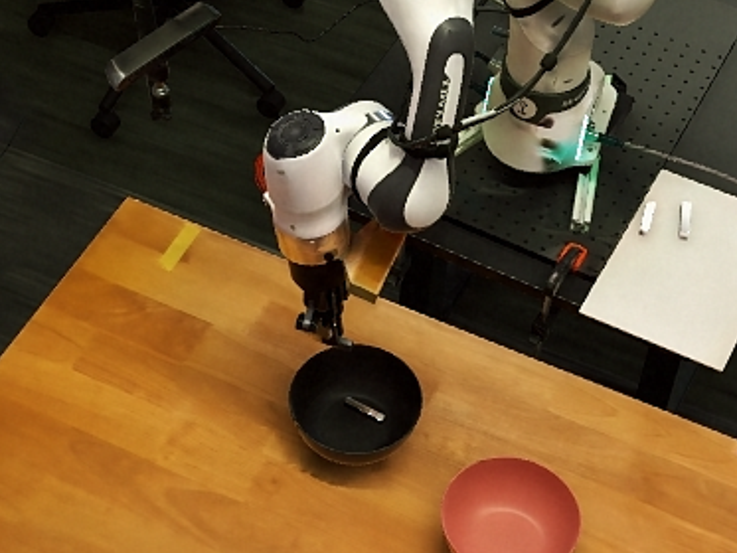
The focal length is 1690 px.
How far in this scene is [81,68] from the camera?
3.663 m

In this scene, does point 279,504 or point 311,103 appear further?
point 311,103

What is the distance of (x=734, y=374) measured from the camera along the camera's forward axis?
10.489 ft

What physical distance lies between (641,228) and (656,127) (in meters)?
0.206

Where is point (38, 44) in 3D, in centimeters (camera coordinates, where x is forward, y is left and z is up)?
(370.7, 73.2, 51.4)

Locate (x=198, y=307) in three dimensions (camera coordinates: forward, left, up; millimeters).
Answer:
(2322, 234, -42)

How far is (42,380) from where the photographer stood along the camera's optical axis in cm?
223.6

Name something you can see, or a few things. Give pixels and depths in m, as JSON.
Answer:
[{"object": "pinkish-red bowl", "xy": [485, 506], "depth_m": 2.129}, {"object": "black bowl", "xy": [336, 376], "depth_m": 2.230}]

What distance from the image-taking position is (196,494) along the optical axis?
2.133 m

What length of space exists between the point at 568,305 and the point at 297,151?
566 millimetres

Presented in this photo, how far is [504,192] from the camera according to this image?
237.5 cm

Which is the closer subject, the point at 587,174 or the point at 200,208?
the point at 587,174

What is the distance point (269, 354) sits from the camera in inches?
89.58

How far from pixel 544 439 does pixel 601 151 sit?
1.460ft

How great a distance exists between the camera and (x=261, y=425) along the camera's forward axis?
7.225ft

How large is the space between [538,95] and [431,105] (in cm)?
44.6

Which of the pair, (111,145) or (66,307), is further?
(111,145)

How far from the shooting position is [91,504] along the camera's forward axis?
211.8 cm
